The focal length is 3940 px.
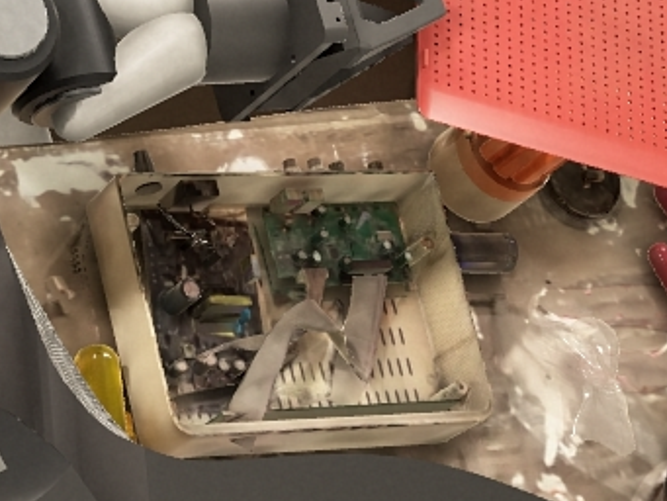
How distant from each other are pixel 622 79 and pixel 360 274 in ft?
0.756

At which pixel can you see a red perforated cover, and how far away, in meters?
[572, 32], 2.026 meters

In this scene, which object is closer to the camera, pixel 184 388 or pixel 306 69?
pixel 306 69

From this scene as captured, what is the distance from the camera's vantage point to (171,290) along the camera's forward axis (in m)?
2.105

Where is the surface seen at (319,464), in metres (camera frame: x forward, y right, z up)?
(1.510, -0.005, -0.082)

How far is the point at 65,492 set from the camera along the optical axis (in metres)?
1.446

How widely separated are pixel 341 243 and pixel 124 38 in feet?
1.122

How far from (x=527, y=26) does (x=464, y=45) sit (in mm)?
44

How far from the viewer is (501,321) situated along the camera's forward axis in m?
2.248

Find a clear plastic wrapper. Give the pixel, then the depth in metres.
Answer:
(593, 355), 2.245 metres

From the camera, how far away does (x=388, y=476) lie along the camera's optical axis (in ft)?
5.001

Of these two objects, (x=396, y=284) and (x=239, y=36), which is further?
(x=396, y=284)

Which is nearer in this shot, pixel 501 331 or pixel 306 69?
pixel 306 69

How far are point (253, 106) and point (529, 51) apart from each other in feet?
0.524

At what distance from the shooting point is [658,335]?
2305 mm

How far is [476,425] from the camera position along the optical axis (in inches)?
86.97

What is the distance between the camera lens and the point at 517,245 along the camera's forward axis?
7.369ft

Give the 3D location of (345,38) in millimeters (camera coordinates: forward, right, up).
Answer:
(1879, 6, 101)

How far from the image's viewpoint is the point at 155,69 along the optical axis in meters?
1.866
